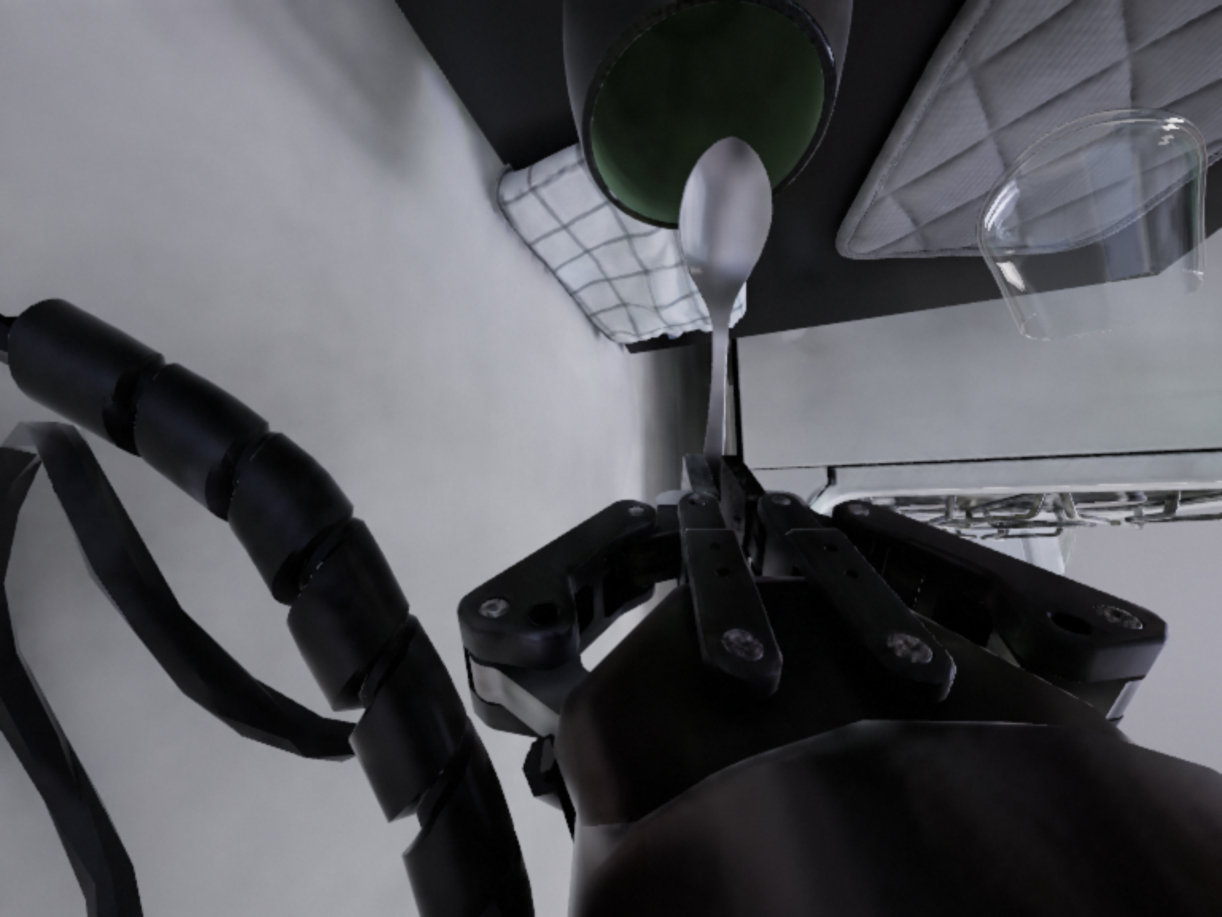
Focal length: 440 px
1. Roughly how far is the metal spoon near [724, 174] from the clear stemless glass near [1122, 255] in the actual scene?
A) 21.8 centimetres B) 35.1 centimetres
A
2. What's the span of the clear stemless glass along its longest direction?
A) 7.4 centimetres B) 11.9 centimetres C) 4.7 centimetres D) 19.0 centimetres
B
